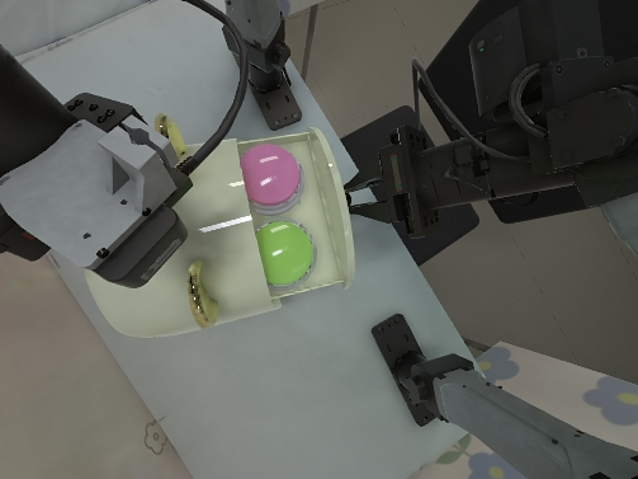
Quick one: the spot at [141, 346] or the spot at [577, 229], which is farther out from the camera? Tell me briefly.
Answer:
The spot at [577, 229], it's more distant.
Give the depth of the spot at [107, 344] relative to the camera. Tell me briefly.
Answer:
Around 44.2 cm.
How far is the spot at [393, 148] from me, looking through this camera? Tell me briefly.
Answer:
Around 24.4 cm.
Calculate the distance from the spot at [577, 229] to the spot at [107, 344]. Tell me briefly.
Answer:
That's roughly 210.4 cm.
What is the Euclidean distance between the spot at [393, 148] and the spot at [244, 57]? Tell me briefly.
Answer:
The distance is about 14.0 cm.
In this picture, how far from the camera is the spot at [244, 57]? Tell me briefly.
Answer:
The depth is 16.7 cm.
Can you tell if the spot at [530, 73] is closer to the camera than the spot at [183, 287]? (yes/no)
Answer:
yes
The spot at [183, 287] is how far from the spot at [530, 73]? Tell me briefly.
Answer:
They're about 31.4 cm apart.
